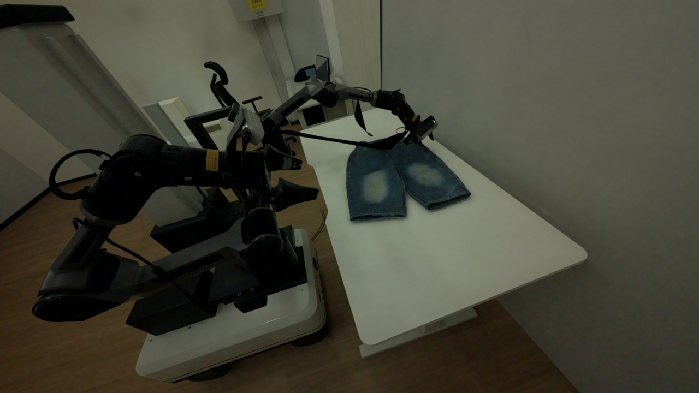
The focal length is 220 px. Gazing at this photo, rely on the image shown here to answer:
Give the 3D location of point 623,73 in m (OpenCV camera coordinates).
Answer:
(0.556, -0.249, 0.446)

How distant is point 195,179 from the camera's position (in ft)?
1.02

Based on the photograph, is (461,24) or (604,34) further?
(461,24)

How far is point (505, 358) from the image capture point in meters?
0.98

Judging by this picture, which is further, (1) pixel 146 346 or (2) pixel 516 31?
(1) pixel 146 346

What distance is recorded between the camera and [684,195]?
0.43 metres

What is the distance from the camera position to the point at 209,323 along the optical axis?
0.91 meters

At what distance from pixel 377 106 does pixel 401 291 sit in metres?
0.62

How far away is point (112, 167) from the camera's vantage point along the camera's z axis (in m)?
0.26

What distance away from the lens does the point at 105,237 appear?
0.30 m

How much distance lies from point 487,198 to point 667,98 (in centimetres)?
39.1

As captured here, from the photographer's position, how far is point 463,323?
3.626 feet

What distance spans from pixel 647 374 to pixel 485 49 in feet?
3.37

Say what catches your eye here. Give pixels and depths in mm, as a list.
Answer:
- screen (323, 60): 2219 mm
- chair (229, 101): 2090 mm

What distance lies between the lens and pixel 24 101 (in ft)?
1.39

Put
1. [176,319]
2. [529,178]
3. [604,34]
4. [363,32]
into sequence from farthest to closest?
1. [363,32]
2. [176,319]
3. [529,178]
4. [604,34]

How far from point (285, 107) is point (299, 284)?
649 mm

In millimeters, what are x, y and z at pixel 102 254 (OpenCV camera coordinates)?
(-410, 96, 365)
